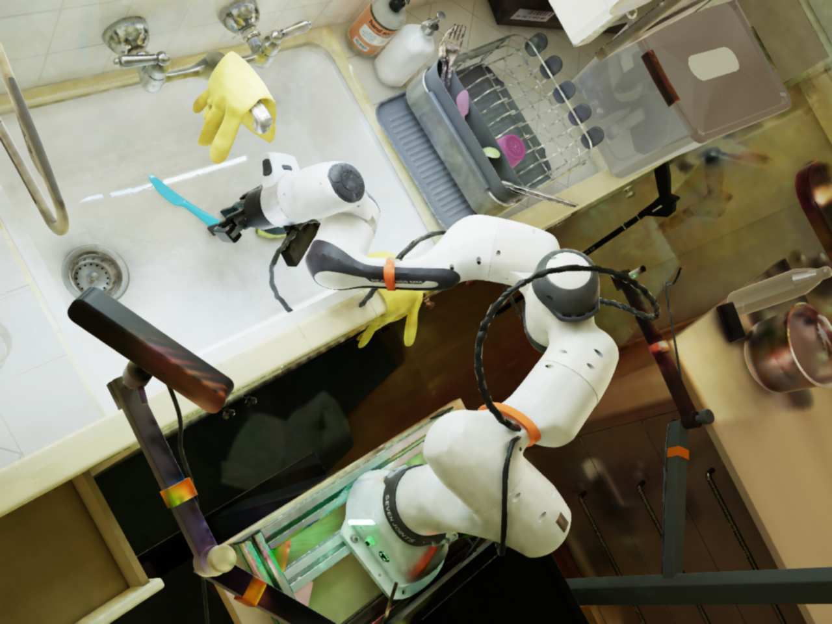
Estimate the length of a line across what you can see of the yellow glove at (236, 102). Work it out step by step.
Physical size ≈ 11.4 cm
Opposite edges: (202, 116), (268, 90)
Size in pixels = sqrt((268 - 202)^2 + (116 - 90)^2) = 71 px
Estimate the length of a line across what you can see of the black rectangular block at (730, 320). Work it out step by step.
Physical size ≈ 9.5 cm
Opposite edges: (724, 303), (738, 339)
Size in pixels = sqrt((738 - 724)^2 + (339 - 303)^2) = 39 px
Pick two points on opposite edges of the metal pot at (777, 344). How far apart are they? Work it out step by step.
Physical size ≈ 20.0 cm
Opposite edges: (788, 310), (788, 391)
Size in pixels = 391 - 310 = 81 px
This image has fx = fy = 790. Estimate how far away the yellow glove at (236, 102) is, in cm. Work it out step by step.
Distance from the camera = focal length * physical size / size in pixels = 790 * 11.4 / 71 = 126.8 cm
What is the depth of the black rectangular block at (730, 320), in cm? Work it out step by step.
Distance from the camera = focal length * physical size / size in pixels = 790 * 9.5 / 39 = 192.4 cm
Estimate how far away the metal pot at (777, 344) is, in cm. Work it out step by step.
Distance from the camera = focal length * physical size / size in pixels = 790 * 20.0 / 81 = 195.1 cm
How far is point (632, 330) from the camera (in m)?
2.89
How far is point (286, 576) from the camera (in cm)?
128.1
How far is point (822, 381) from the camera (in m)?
1.94
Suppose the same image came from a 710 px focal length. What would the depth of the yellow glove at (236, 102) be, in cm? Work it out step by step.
Distance from the camera = focal length * physical size / size in pixels = 710 * 11.4 / 71 = 114.0 cm
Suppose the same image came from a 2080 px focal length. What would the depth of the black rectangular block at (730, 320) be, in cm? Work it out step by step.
Distance from the camera = focal length * physical size / size in pixels = 2080 * 9.5 / 39 = 506.7 cm
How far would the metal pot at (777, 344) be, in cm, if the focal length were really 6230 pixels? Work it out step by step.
Distance from the camera = focal length * physical size / size in pixels = 6230 * 20.0 / 81 = 1538.3 cm
